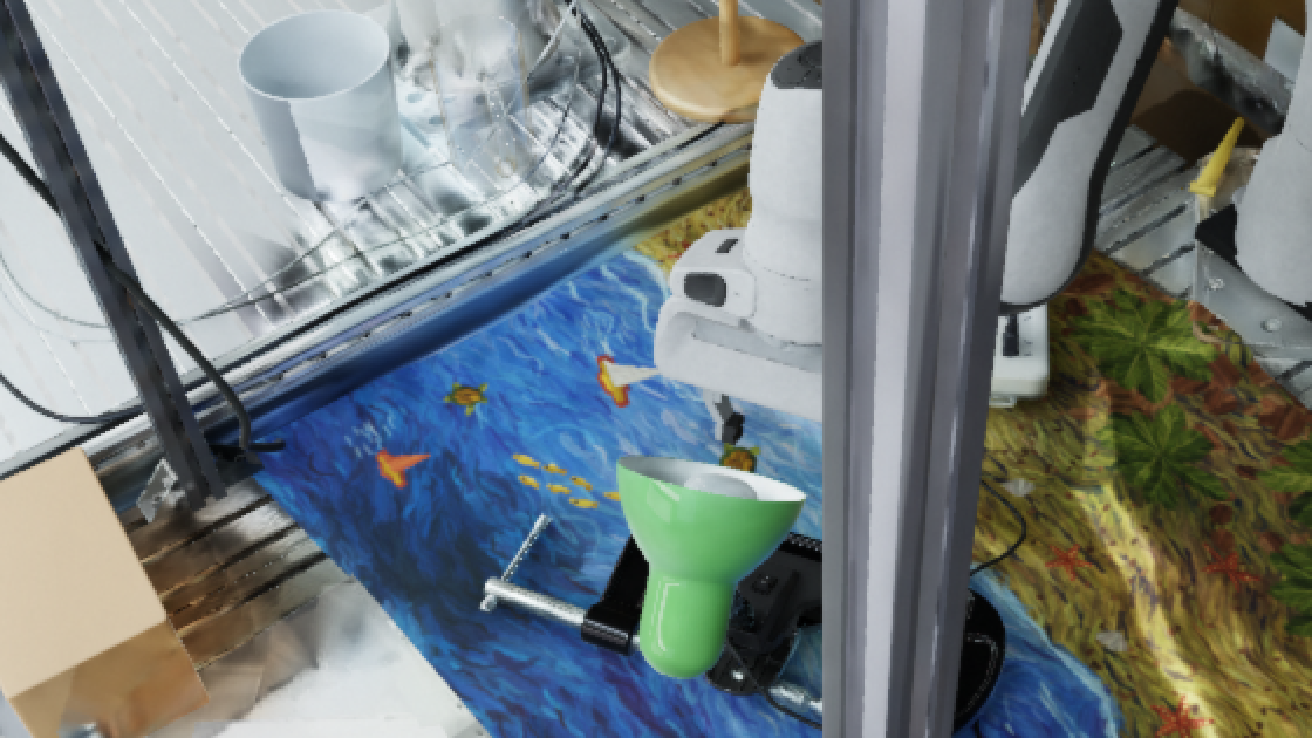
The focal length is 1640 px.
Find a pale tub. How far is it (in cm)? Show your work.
Position in the image: (345, 127)
Edge pixels: (299, 14), (360, 196)
Size in the image = sqrt((360 - 299)^2 + (196 - 14)^2) = 192 px
Real size: about 17.0 cm
Distance from the camera = focal length * real size / size in the image = 1640 * 17.0 / 192 = 145.2 cm
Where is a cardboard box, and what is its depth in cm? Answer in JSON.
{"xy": [66, 673], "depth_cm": 110.5}
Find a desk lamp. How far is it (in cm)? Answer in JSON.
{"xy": [701, 551], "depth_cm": 94.5}
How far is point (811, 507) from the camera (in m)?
1.304
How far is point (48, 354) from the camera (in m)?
1.355
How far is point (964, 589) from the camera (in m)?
0.456
